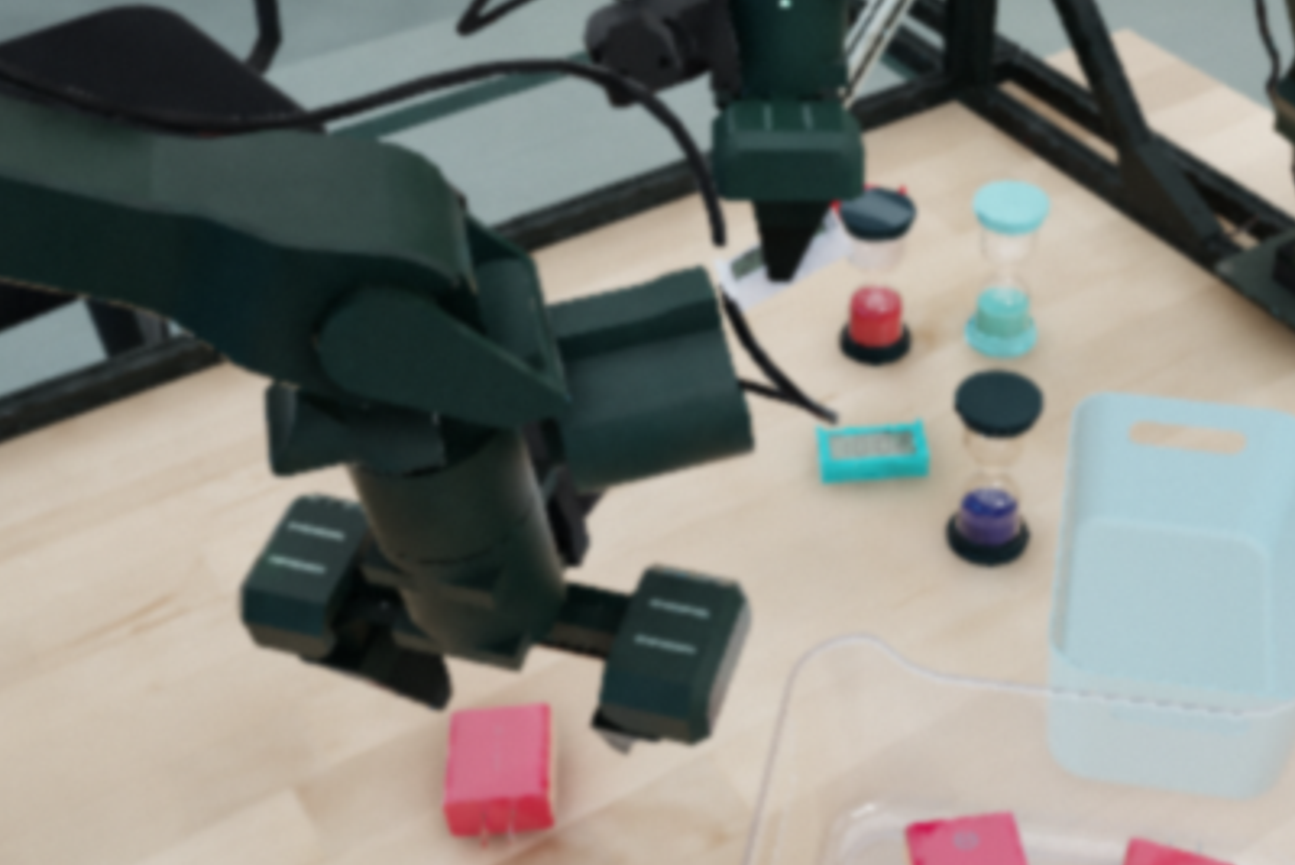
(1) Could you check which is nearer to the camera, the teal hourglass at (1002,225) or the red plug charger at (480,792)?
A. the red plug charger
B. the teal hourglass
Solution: A
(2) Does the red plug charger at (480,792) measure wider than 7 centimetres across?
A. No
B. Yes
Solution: A
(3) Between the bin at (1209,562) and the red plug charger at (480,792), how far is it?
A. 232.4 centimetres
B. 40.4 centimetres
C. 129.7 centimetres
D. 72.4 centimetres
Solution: B
